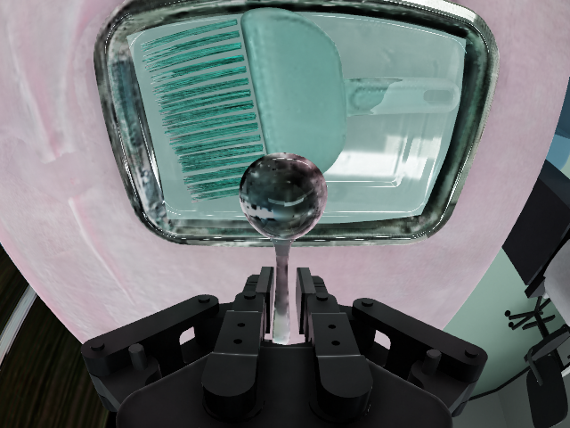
Between the pale green rectangle located at (399, 156) and the green brush located at (300, 85), the one lying at greater depth is the pale green rectangle.
Point (240, 55) sits 13.7cm from the camera.
The depth of the silver spoon located at (286, 199) is 11.5cm.
Between point (229, 234) and point (546, 174), the nearer to the camera turns out to be point (229, 234).
